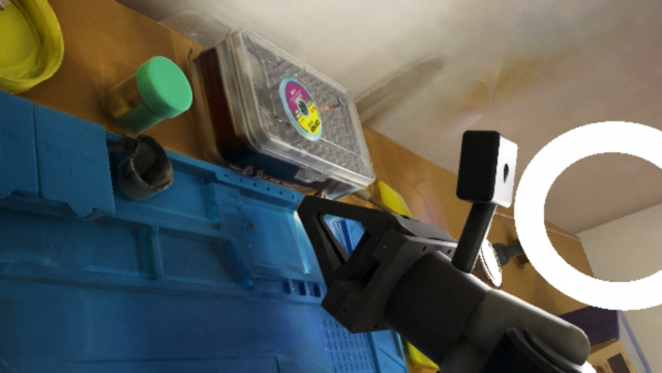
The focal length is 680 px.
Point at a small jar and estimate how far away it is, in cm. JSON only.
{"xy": [122, 109], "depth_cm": 38.8}
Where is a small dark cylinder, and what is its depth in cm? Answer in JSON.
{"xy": [146, 172], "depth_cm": 39.4}
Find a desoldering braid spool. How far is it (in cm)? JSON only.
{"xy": [290, 97], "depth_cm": 46.9}
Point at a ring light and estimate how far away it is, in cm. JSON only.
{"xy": [554, 270], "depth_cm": 59.2}
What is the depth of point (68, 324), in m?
0.315
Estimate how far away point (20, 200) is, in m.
0.309
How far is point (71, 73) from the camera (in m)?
0.384
